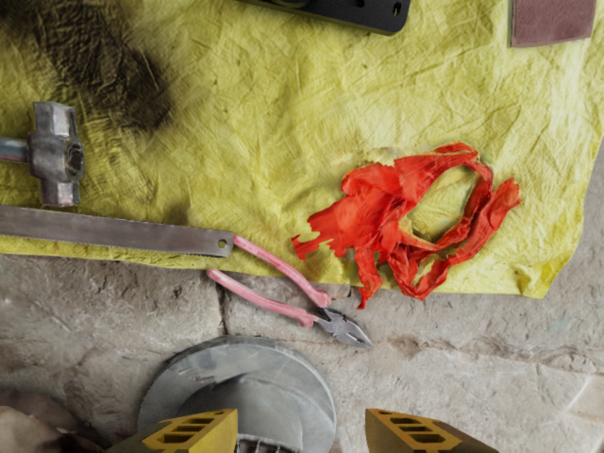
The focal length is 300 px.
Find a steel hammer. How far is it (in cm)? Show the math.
Location: (56, 148)
Endpoints: (42, 101), (42, 202)
Size in the image = 202 - 101 = 101 px
Physical size ~ 8.5 cm
Depth = focal length * physical size / size in the image = 300 * 8.5 / 101 = 25.2 cm
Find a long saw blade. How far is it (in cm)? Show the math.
Location: (202, 243)
Endpoints: (114, 246), (117, 218)
Size in the image = sqrt((117 - 114)**2 + (246 - 218)**2) = 28 px
Physical size ~ 2.9 cm
Depth = focal length * physical size / size in the image = 300 * 2.9 / 28 = 31.1 cm
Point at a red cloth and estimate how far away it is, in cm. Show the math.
Location: (359, 227)
Endpoints: (357, 272), (472, 146)
Size in the image = sqrt((472 - 357)**2 + (272 - 146)**2) = 171 px
Physical size ~ 16.7 cm
Depth = focal length * physical size / size in the image = 300 * 16.7 / 171 = 29.3 cm
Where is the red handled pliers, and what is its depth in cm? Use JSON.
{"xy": [336, 322], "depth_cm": 35.4}
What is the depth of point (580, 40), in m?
0.281
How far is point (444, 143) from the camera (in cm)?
29.8
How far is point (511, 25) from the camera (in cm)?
27.2
